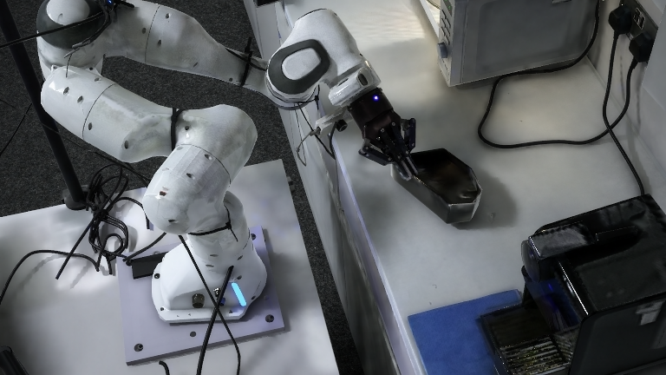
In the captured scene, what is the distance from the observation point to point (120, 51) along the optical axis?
5.137 feet

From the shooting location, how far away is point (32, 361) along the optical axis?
1.661 m

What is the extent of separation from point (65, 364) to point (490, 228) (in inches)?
32.68

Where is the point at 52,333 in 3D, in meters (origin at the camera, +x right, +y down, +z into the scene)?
(-0.539, 0.281, 1.697)

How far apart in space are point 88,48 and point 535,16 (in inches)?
33.39

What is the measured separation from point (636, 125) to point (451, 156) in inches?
15.12

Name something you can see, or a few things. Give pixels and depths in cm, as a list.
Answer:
- black plug (619, 21): 164.7 cm
- power cord (605, 121): 171.2 cm
- black power cable (559, 141): 173.0 cm

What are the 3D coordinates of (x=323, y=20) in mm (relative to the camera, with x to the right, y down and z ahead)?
(-18, -301, 1592)

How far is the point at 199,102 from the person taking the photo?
10.254 feet

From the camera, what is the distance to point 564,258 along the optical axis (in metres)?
1.286

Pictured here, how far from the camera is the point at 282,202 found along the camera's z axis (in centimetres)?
187.4

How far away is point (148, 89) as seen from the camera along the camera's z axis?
318.1 centimetres

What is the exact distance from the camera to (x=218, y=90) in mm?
3158

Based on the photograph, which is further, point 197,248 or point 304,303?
point 304,303

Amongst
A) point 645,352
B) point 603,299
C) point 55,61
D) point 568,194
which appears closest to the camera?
point 603,299

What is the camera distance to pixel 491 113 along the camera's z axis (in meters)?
1.796

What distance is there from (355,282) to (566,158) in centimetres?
57.7

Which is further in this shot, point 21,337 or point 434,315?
point 21,337
